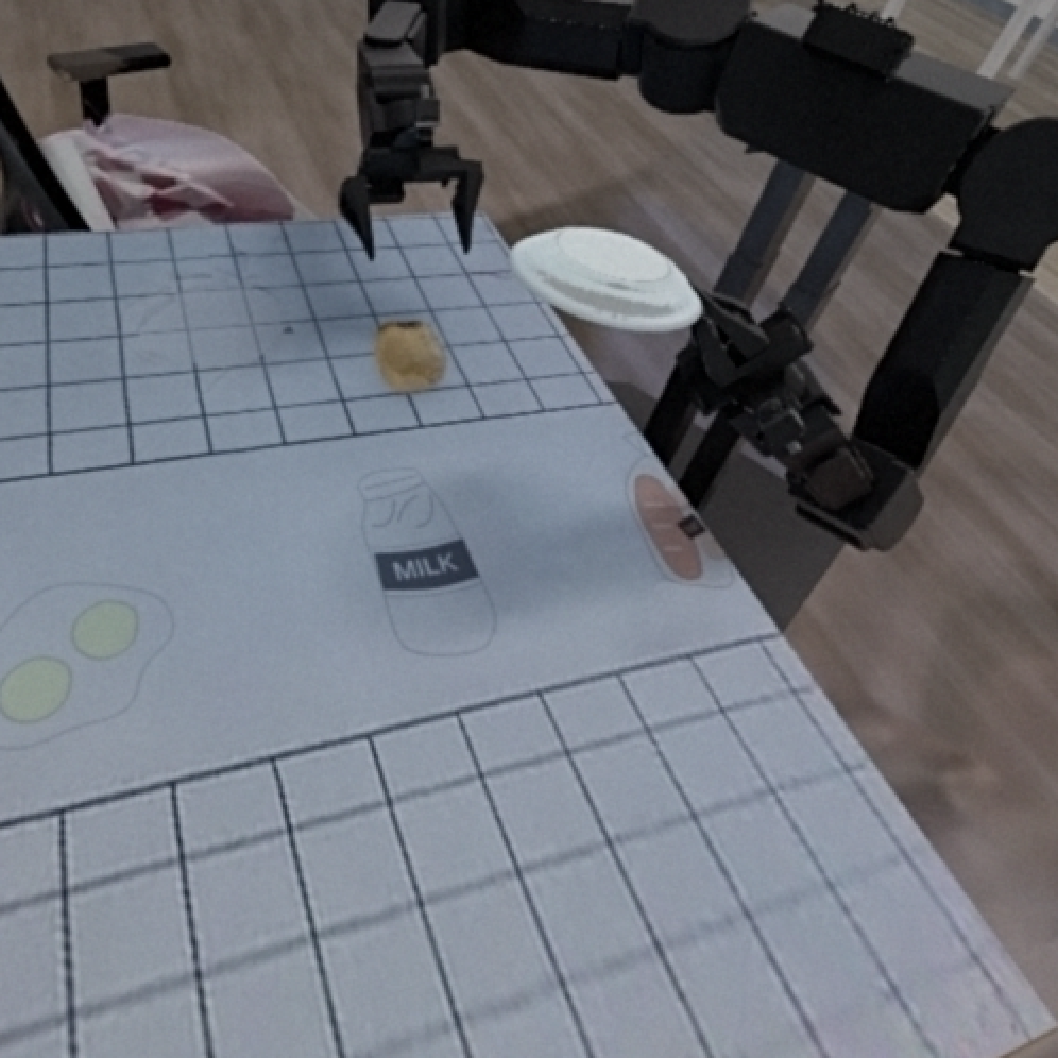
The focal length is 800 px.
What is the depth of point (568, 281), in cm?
58.7
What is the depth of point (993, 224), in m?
0.781
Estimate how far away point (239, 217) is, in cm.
148.1
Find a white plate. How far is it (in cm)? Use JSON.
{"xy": [621, 279], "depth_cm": 58.6}
